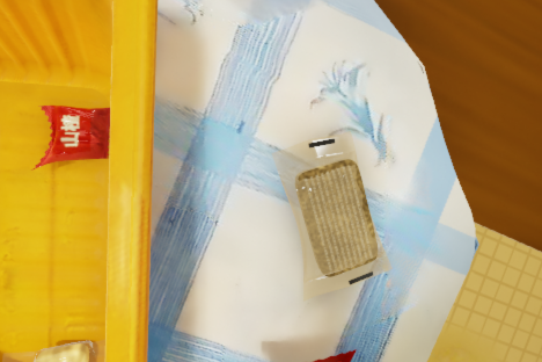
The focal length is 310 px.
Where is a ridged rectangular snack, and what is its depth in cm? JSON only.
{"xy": [336, 198], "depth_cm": 15.8}
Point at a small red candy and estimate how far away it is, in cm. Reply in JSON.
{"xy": [79, 138], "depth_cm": 13.8}
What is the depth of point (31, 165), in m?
0.151
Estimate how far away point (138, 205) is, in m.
0.100
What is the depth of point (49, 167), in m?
0.152
